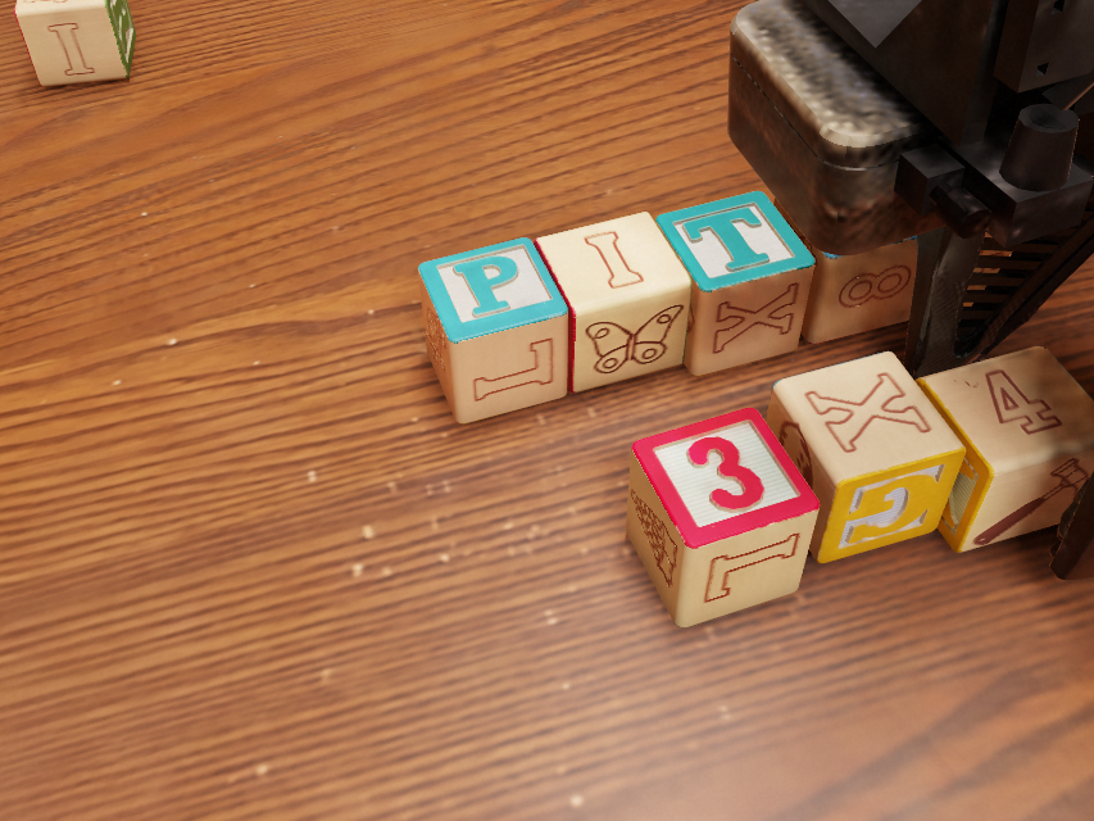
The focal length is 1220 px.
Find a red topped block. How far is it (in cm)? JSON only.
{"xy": [711, 518], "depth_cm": 24.6}
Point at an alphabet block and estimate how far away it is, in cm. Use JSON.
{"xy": [494, 311], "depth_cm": 29.0}
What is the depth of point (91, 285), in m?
0.352
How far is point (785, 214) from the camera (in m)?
0.310
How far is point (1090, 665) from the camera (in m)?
0.252
